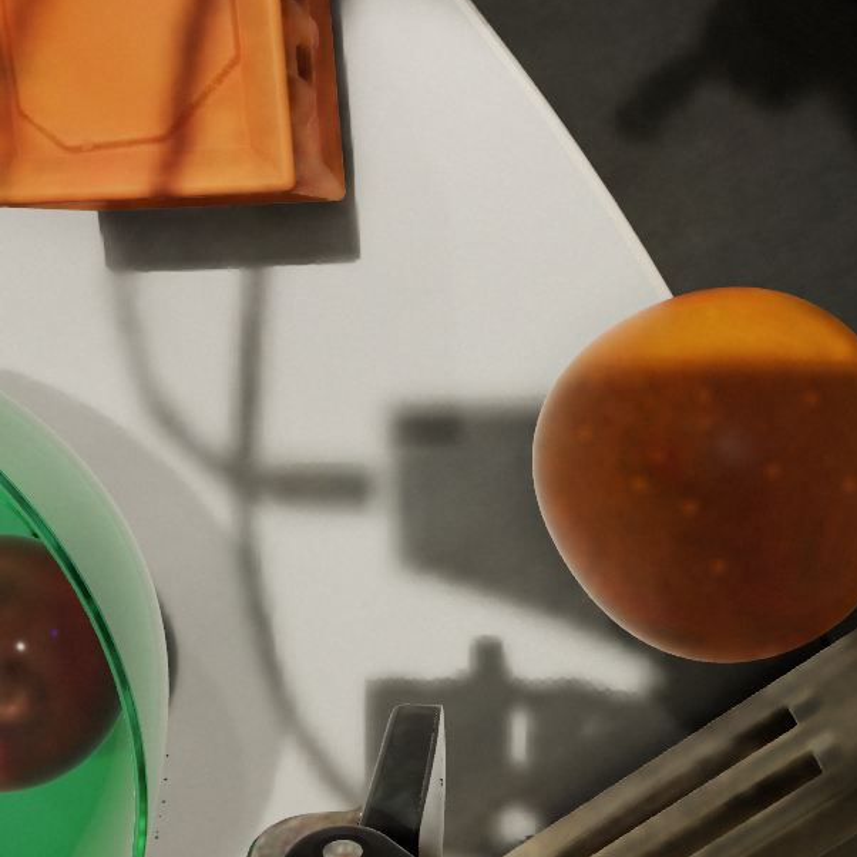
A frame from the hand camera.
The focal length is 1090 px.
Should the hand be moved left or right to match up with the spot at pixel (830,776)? Right
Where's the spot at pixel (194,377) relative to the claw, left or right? Left
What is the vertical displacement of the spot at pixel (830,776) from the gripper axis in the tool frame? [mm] 26 mm down
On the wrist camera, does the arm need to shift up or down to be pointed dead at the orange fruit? Up
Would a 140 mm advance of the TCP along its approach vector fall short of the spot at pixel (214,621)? No
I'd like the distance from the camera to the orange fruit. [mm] 173 mm
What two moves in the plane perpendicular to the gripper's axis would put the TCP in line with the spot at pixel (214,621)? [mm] 104 mm left; 12 mm down
